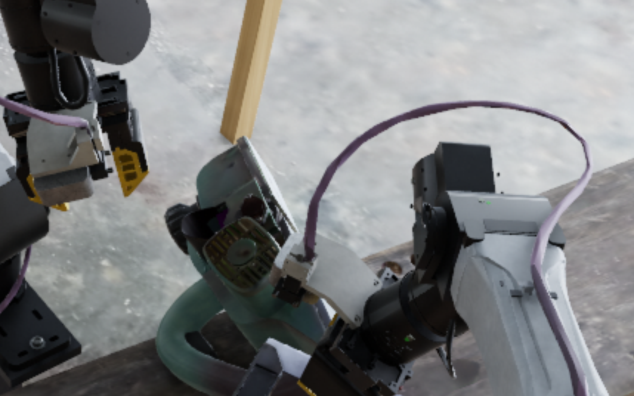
* **nearest pick (the spot at pixel <609, 380>, the spot at pixel <213, 37>):** the spot at pixel <609, 380>
* **larger camera distance the spot at pixel <379, 8> or the spot at pixel <283, 203>:** the spot at pixel <379, 8>
* **lens-to-spot at pixel <392, 145> distance:** 2.56 m
* **the spot at pixel <609, 380> to the spot at pixel <379, 8> dist:** 1.73 m
* **depth reading for the spot at pixel <16, 311>:** 1.25 m
* **depth reading for the spot at pixel <277, 0>:** 2.30 m
